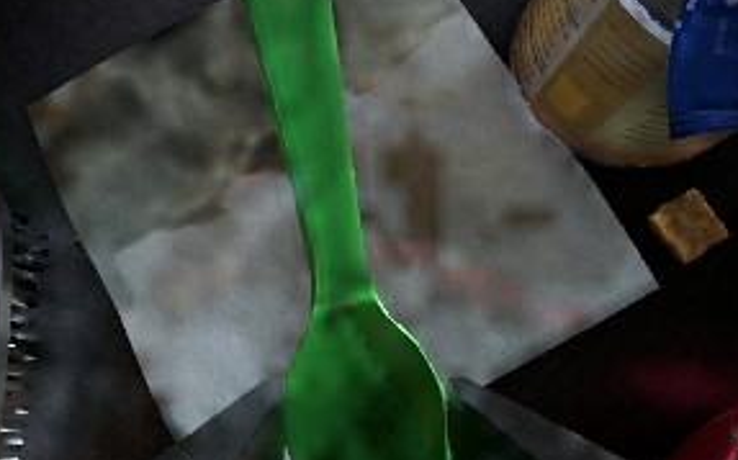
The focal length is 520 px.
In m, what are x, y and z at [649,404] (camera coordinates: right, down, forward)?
(0.090, 0.058, 0.181)

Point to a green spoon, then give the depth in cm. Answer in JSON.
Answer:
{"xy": [392, 415], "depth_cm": 10.8}

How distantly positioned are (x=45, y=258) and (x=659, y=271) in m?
0.217

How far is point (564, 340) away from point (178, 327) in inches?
5.14

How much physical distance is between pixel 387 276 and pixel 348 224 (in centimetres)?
7.8

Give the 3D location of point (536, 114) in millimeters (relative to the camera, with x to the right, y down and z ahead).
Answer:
(58, -40, 201)

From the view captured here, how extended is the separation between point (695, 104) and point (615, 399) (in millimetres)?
99

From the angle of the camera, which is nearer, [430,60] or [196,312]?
[196,312]

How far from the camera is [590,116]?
7.15 inches

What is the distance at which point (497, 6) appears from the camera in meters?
0.216

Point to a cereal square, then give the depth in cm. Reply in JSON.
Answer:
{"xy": [685, 212], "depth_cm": 19.7}

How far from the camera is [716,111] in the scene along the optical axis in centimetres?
13.1

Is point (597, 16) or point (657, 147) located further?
point (657, 147)

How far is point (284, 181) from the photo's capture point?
0.188m

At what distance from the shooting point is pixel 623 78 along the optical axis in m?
0.162

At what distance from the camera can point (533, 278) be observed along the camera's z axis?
0.610 ft

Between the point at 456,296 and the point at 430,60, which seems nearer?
the point at 456,296

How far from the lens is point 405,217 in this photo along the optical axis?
0.618 ft

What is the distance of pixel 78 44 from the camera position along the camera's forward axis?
0.197 metres
